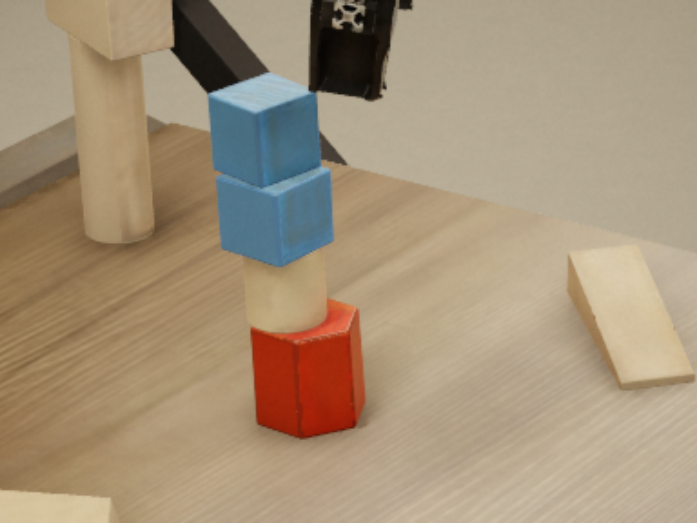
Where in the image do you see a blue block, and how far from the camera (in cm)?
[284,209], 124.4 cm

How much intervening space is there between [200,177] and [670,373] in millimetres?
289

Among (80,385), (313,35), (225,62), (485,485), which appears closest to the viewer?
(313,35)

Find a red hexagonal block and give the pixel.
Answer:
[311,402]

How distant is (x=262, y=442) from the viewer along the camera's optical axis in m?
1.282

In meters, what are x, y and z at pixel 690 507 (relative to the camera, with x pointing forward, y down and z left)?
(1.221, 0.086, -0.120)

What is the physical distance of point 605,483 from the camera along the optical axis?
4.067 ft

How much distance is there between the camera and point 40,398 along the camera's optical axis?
1.324 metres

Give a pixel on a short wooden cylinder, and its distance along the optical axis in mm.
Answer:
(267, 311), 1269 mm

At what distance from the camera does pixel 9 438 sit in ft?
4.246

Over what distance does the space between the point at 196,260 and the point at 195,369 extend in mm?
103

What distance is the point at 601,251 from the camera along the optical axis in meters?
1.378

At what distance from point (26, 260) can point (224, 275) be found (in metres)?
0.086

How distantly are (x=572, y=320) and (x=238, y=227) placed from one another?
171 mm

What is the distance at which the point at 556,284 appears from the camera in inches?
55.00

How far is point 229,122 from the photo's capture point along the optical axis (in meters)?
1.244

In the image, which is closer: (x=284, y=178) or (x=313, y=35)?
(x=313, y=35)

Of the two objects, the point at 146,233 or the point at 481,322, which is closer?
the point at 481,322

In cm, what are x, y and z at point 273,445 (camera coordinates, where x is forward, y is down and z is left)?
(127.9, 6.8, 2.8)

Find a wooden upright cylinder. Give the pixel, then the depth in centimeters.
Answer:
[118, 186], 144.1 centimeters

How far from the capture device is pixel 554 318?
4.487ft
